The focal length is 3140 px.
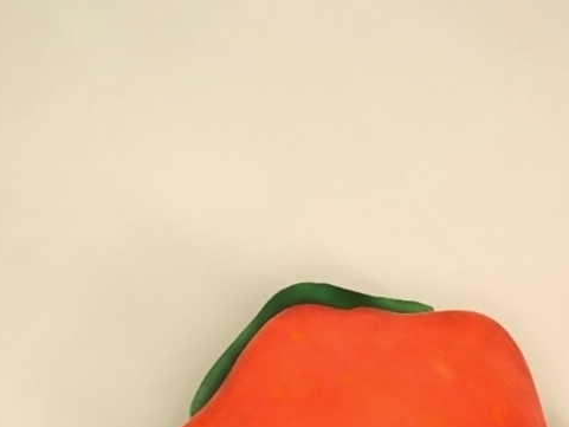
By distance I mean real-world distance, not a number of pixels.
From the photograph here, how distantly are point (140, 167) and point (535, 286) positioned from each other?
60mm

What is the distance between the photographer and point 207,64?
1.531 ft

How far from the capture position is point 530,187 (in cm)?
46.4

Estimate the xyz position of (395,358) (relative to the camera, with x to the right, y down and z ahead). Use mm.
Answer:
(14, 18, 389)

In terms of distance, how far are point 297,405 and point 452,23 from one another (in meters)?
0.108

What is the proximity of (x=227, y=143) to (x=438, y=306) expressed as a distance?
1.56 inches

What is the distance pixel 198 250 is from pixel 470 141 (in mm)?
46

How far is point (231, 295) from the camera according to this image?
446 mm

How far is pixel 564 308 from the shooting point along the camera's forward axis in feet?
1.490

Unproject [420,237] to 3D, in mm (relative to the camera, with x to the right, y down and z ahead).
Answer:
(20, 3, 456)

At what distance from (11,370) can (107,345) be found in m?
0.014

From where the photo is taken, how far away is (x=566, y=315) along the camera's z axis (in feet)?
1.488

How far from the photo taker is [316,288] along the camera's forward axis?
401 millimetres

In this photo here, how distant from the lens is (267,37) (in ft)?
1.545

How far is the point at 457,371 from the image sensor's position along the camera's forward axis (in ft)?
1.281

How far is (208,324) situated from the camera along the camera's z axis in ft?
1.454

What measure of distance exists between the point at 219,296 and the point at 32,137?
0.037 metres

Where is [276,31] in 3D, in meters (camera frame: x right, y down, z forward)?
(-0.001, -0.027, 0.472)
